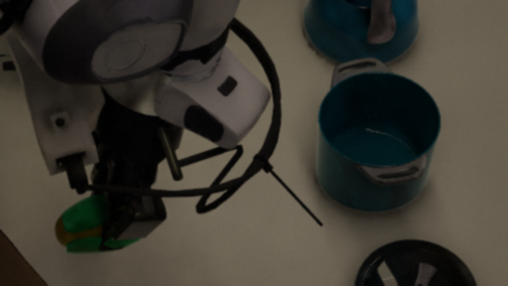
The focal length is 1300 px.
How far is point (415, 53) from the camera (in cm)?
136.4
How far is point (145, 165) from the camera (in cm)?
101.0
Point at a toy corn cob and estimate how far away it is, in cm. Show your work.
Location: (71, 232)
Edges: (78, 201), (87, 254)
Span in the image = sqrt((87 - 78)^2 + (254 - 201)^2) = 54 px
Actual span: about 4.6 cm
Depth = focal length * actual span / span in the image = 1300 * 4.6 / 54 = 110.7 cm
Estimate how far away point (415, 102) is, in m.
1.251
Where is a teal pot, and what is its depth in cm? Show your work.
Location: (367, 108)
Edges: (356, 210), (392, 71)
Span in the image = sqrt((392 - 356)^2 + (210 - 71)^2) = 144 px
Actual span: about 13.7 cm
Depth = focal length * actual span / span in the image = 1300 * 13.7 / 144 = 123.7 cm
